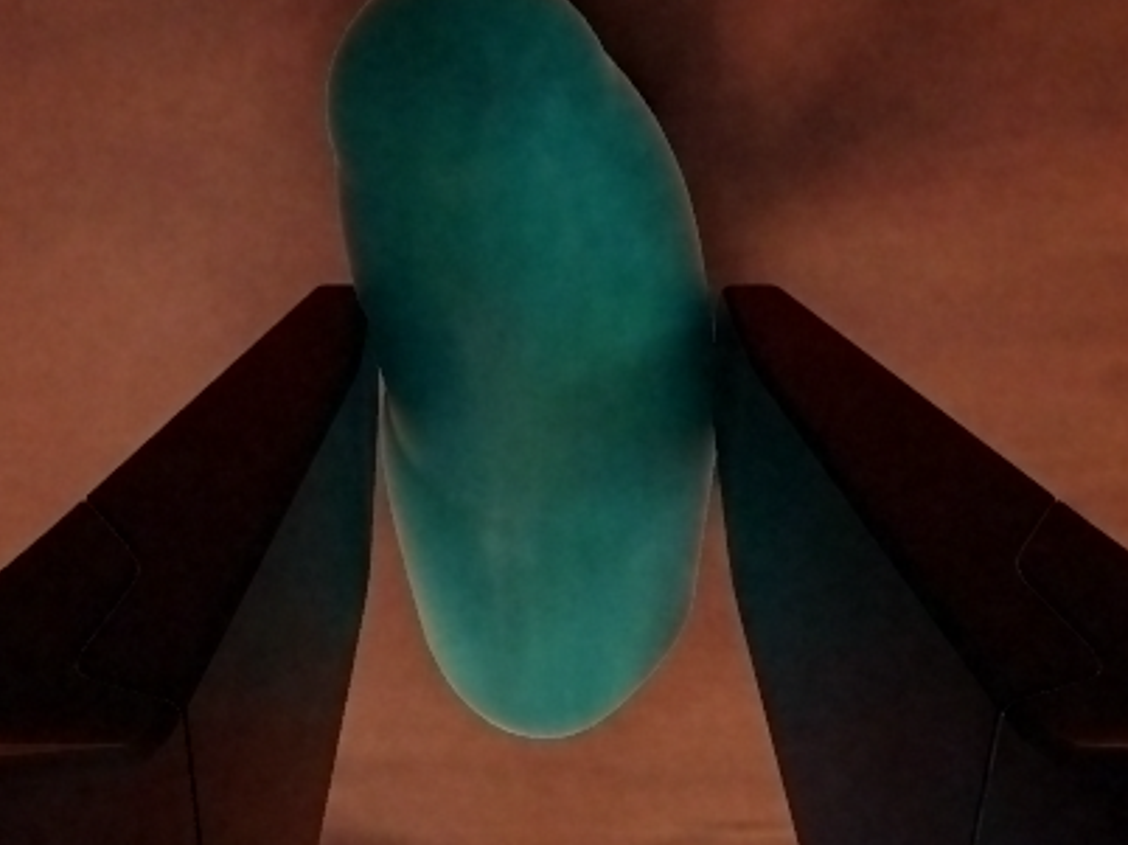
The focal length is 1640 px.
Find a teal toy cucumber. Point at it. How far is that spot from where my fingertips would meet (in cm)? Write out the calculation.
Where the fingertips would meet: at (524, 349), depth ~ 12.0 cm
Teal toy cucumber: at (486, 189), depth ~ 9.8 cm
Forward = object depth - fingertip depth = 9.8 - 12.0 = -2.2 cm
Right of the fingertips ~ -0.3 cm
Down from the fingertips ~ -1.2 cm
Total distance = sqrt(forward**2 + right**2 + down**2) = sqrt((-2.2)**2 + (-0.3)**2 + (-1.2)**2) = 2.5 cm
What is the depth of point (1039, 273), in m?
0.124
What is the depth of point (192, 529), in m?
0.082
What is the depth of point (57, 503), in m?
0.160
